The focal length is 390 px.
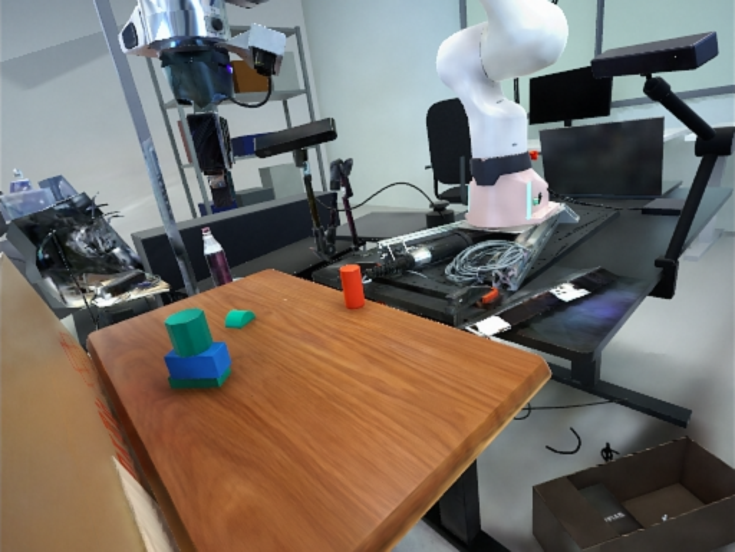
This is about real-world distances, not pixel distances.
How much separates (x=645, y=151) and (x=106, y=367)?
1.252 m

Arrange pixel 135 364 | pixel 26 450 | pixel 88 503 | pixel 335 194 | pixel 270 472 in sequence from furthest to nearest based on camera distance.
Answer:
pixel 335 194 → pixel 135 364 → pixel 270 472 → pixel 88 503 → pixel 26 450

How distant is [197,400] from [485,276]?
1.529 feet

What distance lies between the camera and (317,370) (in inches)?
17.26

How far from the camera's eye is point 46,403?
0.856 feet

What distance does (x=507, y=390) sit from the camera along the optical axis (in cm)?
36.3

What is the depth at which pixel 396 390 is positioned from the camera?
385mm

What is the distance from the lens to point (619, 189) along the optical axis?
1.099 m

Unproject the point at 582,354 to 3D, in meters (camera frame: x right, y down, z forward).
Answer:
(0.260, 0.095, 0.469)

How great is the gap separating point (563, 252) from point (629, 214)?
350 mm

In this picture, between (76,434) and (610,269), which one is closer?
(76,434)

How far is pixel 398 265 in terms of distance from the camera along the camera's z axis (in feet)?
2.471

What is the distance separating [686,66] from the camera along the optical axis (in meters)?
0.473

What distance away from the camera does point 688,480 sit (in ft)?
3.307

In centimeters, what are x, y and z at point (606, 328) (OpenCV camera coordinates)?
(31.4, 6.9, 50.8)

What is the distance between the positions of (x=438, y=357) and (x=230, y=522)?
24.9cm

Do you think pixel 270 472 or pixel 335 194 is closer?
pixel 270 472
